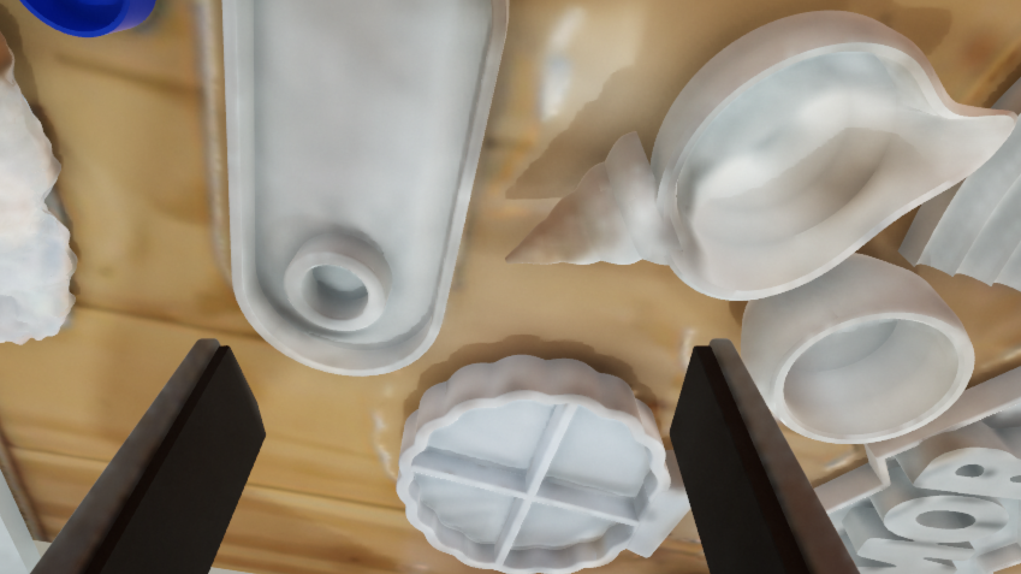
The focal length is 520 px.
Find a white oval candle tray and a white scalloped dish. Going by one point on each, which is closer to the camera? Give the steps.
White oval candle tray: at (410, 43), depth ≈ 13.7 cm
White scalloped dish: at (603, 461), depth ≈ 20.6 cm
Depths: 13.7 < 20.6
Closer: white oval candle tray
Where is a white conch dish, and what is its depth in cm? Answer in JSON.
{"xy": [737, 161], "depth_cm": 14.6}
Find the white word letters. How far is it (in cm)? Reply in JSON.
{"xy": [936, 532], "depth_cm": 20.4}
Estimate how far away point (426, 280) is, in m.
0.174
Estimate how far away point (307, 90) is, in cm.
14.5
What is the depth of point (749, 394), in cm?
8.9
